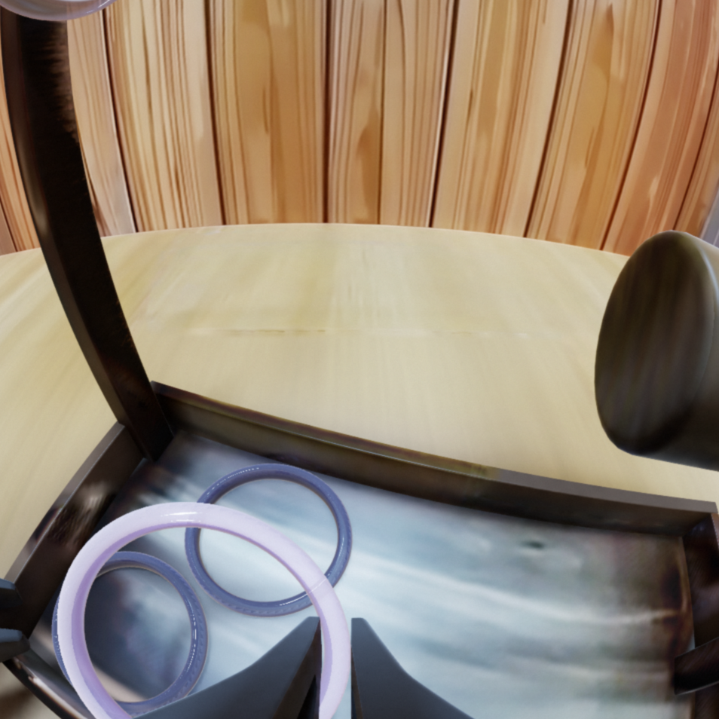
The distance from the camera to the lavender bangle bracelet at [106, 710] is 5 cm.
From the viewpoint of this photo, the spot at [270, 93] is 34 cm away.
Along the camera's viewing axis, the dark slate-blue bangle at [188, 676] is 9 cm out.
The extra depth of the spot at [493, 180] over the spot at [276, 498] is 25 cm.
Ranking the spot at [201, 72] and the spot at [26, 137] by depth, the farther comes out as the spot at [201, 72].
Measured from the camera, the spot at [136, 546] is 13 cm away.
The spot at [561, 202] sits 43 cm from the camera.
